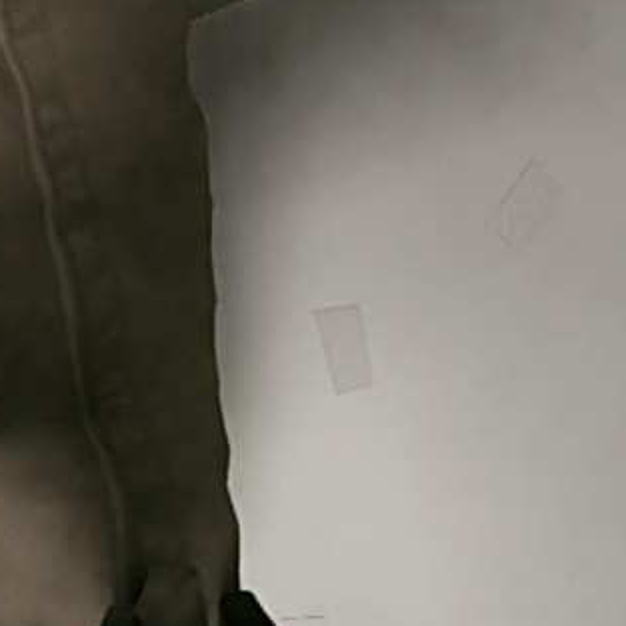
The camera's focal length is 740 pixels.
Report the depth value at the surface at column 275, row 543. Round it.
27 centimetres.
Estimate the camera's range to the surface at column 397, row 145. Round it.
Somewhere near 24 centimetres.
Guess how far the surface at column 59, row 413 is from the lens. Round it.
Around 10 centimetres.
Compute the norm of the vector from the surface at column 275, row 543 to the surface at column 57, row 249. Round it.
Best guess: 20 centimetres.
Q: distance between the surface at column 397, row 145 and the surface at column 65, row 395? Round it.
Looks like 17 centimetres.
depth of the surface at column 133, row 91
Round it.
About 9 centimetres.
